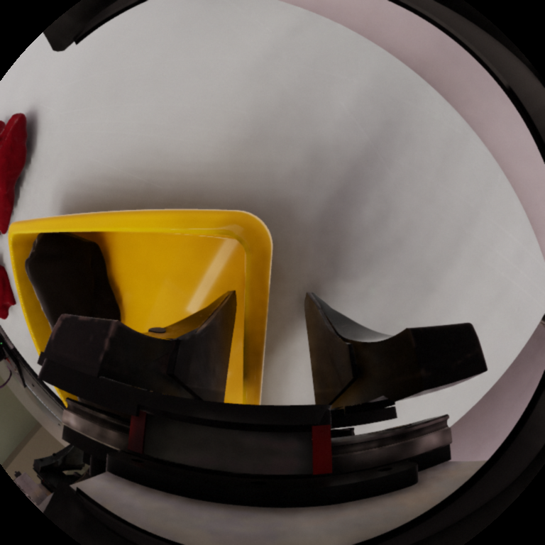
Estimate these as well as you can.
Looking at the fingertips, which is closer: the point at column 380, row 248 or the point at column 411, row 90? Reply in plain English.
The point at column 380, row 248 is closer.
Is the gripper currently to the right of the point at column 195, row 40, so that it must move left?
Yes
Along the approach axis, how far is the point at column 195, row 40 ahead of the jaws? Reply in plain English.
Approximately 14.3 cm.
